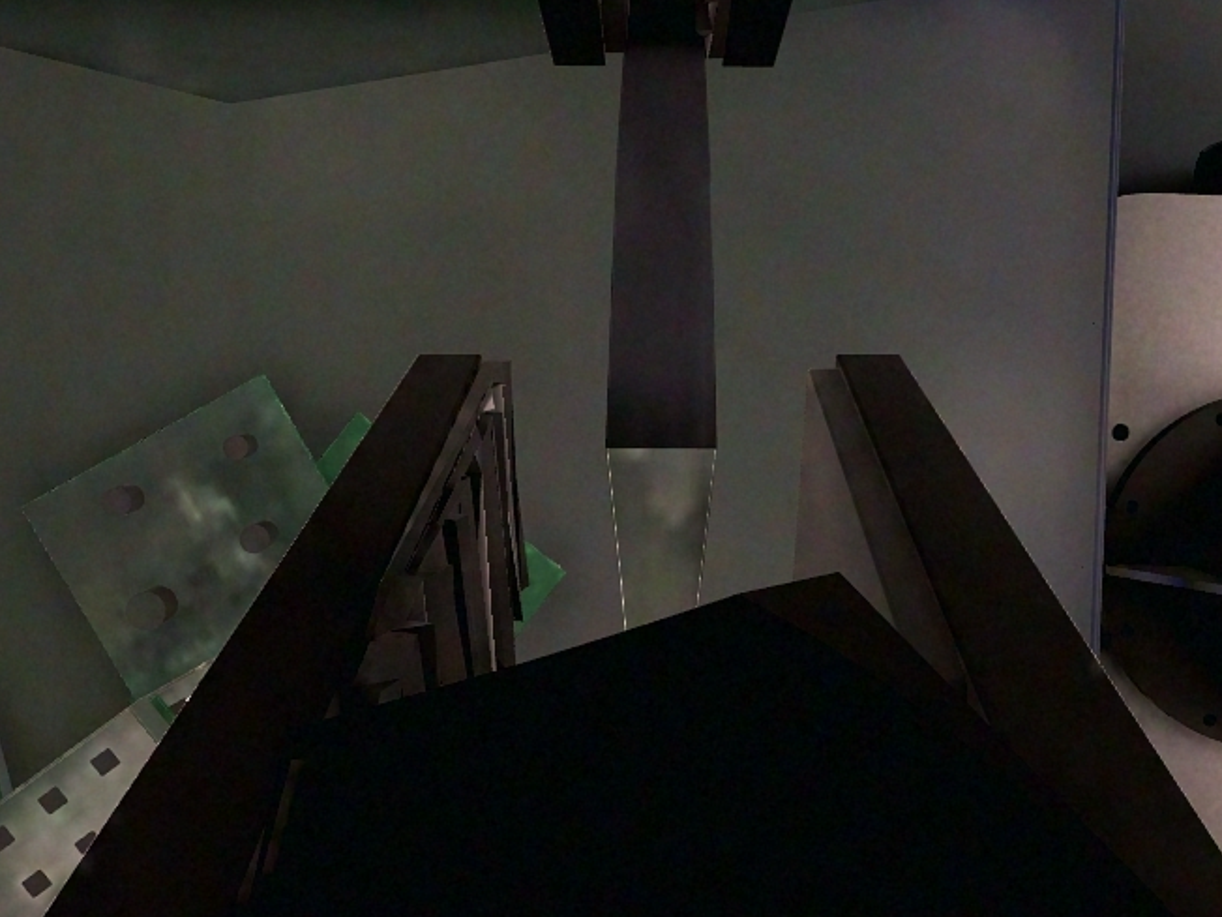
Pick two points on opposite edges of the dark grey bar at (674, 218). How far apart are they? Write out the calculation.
Actual size ≈ 1.1 cm
Edges: (613, 218), (711, 218)
Apparent size = 711 − 613 = 98 px
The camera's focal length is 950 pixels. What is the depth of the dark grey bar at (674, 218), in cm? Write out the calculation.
Depth = focal length × actual size ÷ apparent size = 950 × 1.1 ÷ 98 = 10.7 cm
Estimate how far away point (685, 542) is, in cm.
9.9
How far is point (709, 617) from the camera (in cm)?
1.9
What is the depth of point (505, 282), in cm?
21.1
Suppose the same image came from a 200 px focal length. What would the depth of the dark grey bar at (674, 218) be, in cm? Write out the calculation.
Depth = focal length × actual size ÷ apparent size = 200 × 1.1 ÷ 98 = 2.2 cm
